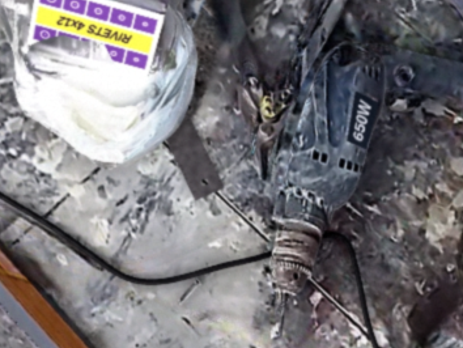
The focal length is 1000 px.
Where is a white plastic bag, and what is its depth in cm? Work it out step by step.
Pixel: (102, 114)
Endpoints: (13, 75), (196, 46)
Apparent size = √((196 − 13)² + (75 − 46)²) = 185 px
Actual size ≈ 17.5 cm
Depth = focal length × actual size / apparent size = 1000 × 17.5 / 185 = 94.6 cm
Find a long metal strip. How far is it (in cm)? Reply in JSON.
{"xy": [46, 336], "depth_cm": 87.1}
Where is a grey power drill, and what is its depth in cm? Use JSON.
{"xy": [323, 128], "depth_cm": 95.2}
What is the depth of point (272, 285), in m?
0.913
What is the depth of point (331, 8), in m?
1.055
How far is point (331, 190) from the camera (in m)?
0.935
